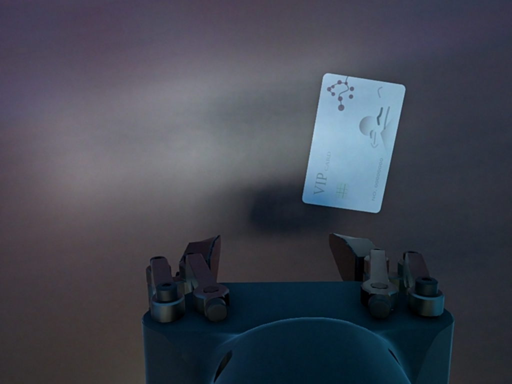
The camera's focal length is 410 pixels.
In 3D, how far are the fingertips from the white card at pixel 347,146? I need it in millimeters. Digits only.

82

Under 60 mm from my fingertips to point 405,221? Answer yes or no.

No.

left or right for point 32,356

left

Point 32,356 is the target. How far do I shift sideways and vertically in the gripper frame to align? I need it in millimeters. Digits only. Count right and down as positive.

-173, 102

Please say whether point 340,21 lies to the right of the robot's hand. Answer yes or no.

Yes.

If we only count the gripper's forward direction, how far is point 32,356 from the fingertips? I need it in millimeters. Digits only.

43

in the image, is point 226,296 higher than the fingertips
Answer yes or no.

No.

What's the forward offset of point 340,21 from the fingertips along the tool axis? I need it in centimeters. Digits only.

4.2

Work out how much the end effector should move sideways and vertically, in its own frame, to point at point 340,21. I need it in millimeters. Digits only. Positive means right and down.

43, -129

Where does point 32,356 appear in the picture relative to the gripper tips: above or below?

Below.

